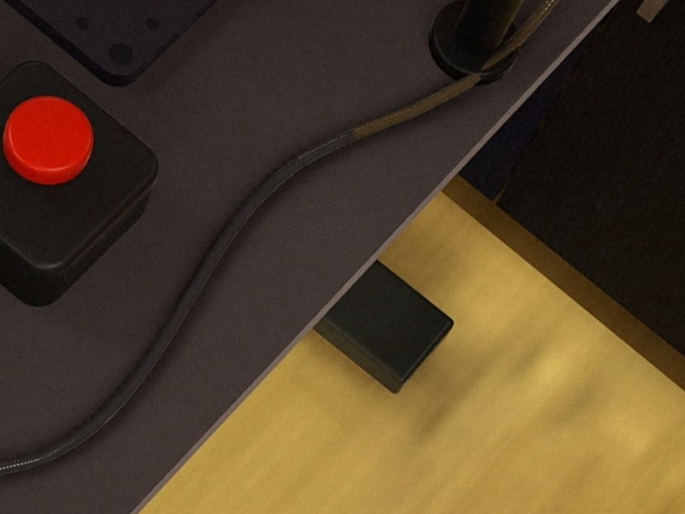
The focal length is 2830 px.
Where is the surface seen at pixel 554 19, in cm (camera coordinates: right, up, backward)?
(11.4, 12.7, -151.8)

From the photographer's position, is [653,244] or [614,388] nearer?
[653,244]

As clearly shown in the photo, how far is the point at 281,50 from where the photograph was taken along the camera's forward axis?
1.471 m

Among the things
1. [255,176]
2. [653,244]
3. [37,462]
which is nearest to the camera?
[37,462]

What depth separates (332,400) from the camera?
7.707 ft

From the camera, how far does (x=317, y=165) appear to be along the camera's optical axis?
1.446 meters

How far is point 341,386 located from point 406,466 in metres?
0.087

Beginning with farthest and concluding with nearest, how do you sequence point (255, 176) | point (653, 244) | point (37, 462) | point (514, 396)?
point (514, 396) > point (653, 244) > point (255, 176) > point (37, 462)

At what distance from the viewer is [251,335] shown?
1.395m

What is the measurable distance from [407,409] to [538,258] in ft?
0.632

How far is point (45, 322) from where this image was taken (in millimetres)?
1373

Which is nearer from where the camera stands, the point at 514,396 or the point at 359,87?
the point at 359,87

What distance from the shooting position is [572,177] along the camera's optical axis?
224.7cm

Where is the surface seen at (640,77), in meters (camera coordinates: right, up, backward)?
(0.221, 0.133, -2.098)

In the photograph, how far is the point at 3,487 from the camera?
133.2 cm

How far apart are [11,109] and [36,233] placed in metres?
0.067

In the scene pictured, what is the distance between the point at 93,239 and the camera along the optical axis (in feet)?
4.431

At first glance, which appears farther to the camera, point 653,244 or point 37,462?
point 653,244

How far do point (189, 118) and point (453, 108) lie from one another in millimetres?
141

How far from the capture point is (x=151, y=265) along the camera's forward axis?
1.400 meters

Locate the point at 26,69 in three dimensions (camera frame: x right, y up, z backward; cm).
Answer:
(-15.4, 9.1, -138.1)

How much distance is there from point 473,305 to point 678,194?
30.0cm

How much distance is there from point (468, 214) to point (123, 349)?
1.101 m
